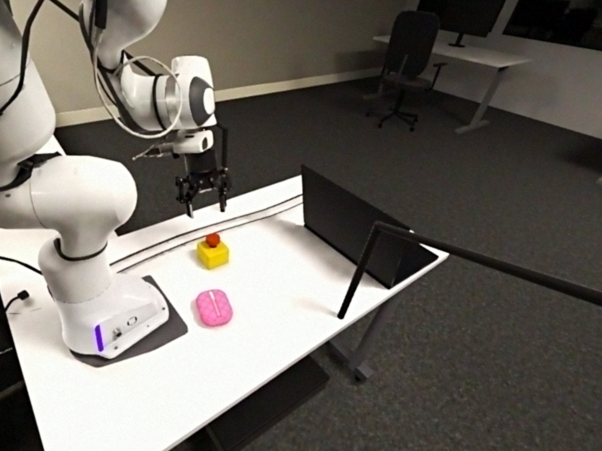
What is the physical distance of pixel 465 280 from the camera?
227.8cm

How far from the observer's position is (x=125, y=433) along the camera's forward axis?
508 mm

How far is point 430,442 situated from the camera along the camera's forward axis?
54.26 inches

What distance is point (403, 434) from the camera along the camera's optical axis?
4.516 feet

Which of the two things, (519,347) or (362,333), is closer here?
(362,333)

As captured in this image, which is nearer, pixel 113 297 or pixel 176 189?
pixel 113 297

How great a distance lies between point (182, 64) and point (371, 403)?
1.453 metres

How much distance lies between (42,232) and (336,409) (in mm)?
1313

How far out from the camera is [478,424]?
58.71 inches

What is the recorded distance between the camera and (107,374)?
1.913 feet

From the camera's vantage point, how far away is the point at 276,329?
2.519ft

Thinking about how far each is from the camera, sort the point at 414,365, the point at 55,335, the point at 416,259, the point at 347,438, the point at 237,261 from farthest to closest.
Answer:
the point at 414,365 > the point at 347,438 > the point at 416,259 > the point at 237,261 > the point at 55,335

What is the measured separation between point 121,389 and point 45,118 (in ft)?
1.648

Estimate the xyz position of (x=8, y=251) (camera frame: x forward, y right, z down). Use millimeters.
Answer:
(809, -844, 74)

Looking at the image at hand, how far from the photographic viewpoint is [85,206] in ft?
1.378

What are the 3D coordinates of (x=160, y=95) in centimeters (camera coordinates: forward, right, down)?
(59.9, -26.4, -23.3)

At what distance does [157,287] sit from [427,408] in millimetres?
1317
